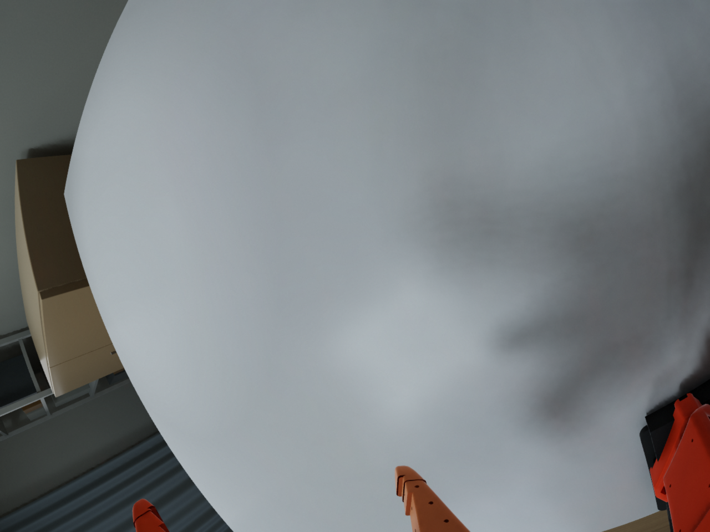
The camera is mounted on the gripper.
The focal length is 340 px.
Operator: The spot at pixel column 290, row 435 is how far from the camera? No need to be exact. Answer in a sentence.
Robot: The spot at pixel column 290, row 435 lies at roughly 0.25 m from the camera.
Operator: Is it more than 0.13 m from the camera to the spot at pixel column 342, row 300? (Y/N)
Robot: Y
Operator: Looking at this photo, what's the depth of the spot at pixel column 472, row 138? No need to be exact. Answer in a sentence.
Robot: From the lens, the spot at pixel column 472, row 138 is about 0.14 m away.
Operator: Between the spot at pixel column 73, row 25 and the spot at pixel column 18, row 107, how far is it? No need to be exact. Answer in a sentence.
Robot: A straight line from the spot at pixel column 18, row 107 to the spot at pixel column 73, row 25 would be 0.25 m long.
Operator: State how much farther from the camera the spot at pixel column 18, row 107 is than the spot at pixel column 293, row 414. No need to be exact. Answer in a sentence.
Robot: Relative to the spot at pixel column 293, row 414, the spot at pixel column 18, row 107 is further back by 0.21 m.
